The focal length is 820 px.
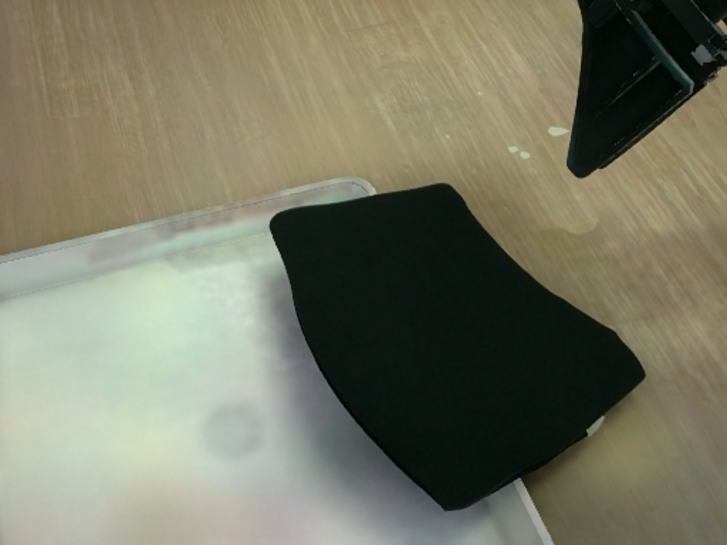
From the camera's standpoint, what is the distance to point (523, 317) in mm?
507

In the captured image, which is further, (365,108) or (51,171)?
(365,108)

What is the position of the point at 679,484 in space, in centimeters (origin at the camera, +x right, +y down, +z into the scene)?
(18.9, 12.7, 48.7)

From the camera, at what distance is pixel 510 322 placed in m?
0.50

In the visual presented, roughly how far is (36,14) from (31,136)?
149mm

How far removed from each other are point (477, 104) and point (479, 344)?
10.30 inches

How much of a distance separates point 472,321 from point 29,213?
319 millimetres

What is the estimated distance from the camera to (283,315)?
1.754ft

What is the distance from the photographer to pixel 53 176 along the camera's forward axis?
595 mm

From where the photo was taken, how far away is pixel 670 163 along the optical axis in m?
0.65

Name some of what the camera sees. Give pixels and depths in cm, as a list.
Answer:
- black folded cloth [411, 325]: 48.5 cm

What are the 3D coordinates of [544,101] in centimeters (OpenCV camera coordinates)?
(15.1, -14.3, 68.1)

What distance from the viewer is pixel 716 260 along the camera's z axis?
0.59 m

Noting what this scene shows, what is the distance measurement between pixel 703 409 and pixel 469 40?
0.38 metres

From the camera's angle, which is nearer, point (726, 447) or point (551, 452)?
point (551, 452)

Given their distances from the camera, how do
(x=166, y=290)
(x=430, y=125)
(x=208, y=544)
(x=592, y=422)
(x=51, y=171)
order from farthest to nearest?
(x=430, y=125) → (x=51, y=171) → (x=166, y=290) → (x=592, y=422) → (x=208, y=544)

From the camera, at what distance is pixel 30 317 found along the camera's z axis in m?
0.52

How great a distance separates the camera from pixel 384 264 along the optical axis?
512 millimetres
